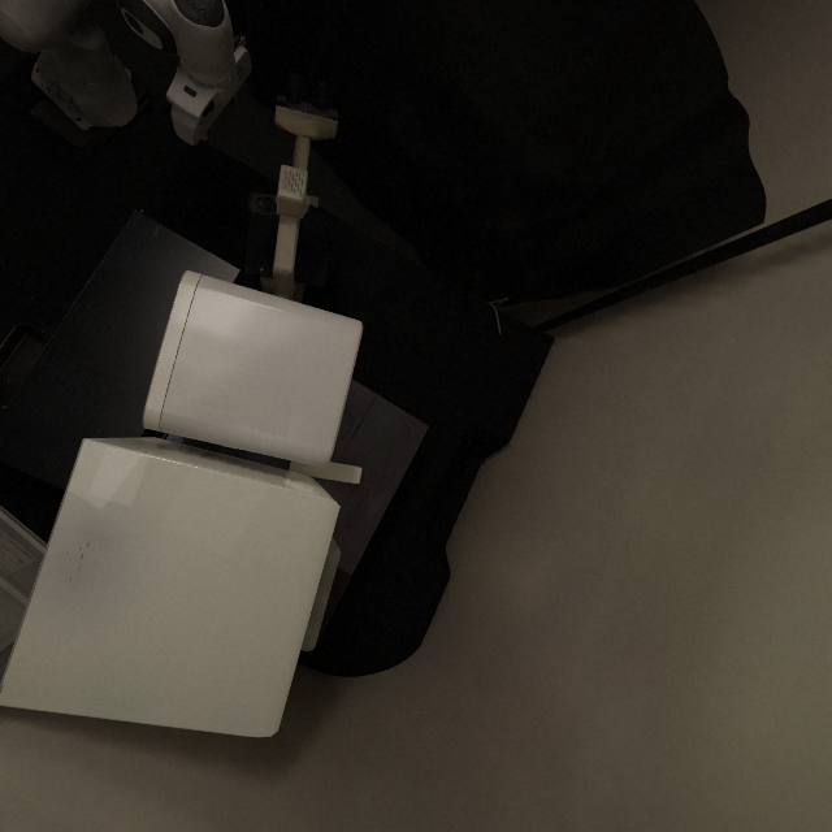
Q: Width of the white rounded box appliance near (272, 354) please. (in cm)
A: 29.0
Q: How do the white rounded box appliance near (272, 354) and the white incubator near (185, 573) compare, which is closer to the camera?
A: white incubator
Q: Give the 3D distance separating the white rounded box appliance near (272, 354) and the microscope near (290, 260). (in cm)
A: 25.3
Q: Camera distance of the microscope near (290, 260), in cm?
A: 99.3
